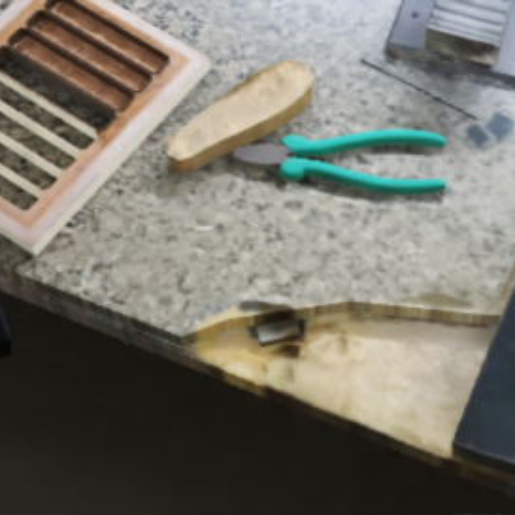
1. Ignore everything else; how wide is the tan wooden block at (x=225, y=132) in centimetres? Format: JSON
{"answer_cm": 4.7}
2. how long the tan wooden block at (x=225, y=132) is in centimetres? Format: JSON
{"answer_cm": 14.5}
